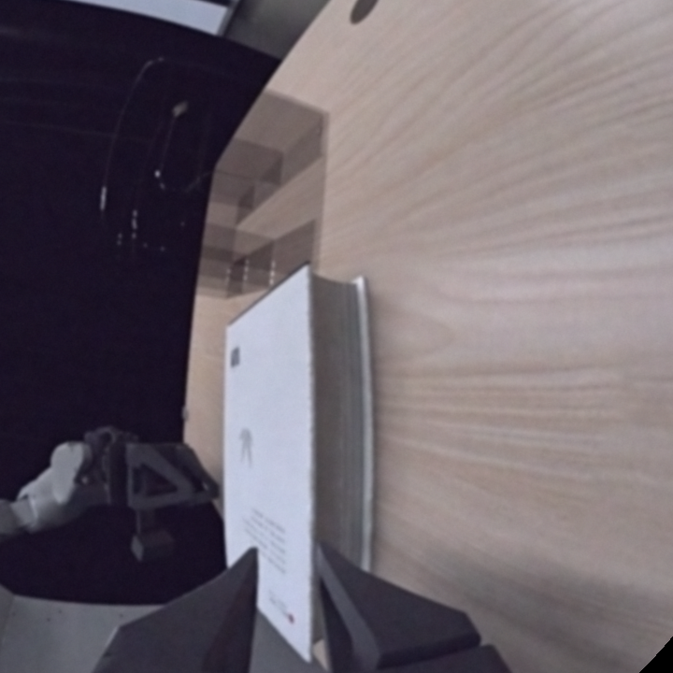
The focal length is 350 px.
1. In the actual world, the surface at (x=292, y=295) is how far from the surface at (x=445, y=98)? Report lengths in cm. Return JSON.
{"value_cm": 13.2}
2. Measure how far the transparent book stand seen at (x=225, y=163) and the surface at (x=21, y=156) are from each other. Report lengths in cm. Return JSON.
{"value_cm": 175.3}
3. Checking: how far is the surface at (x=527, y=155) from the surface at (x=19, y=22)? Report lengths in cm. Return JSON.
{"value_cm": 171.9}
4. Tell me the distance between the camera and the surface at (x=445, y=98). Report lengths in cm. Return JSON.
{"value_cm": 14.2}
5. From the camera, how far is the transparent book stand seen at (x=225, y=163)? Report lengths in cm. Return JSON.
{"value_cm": 19.6}
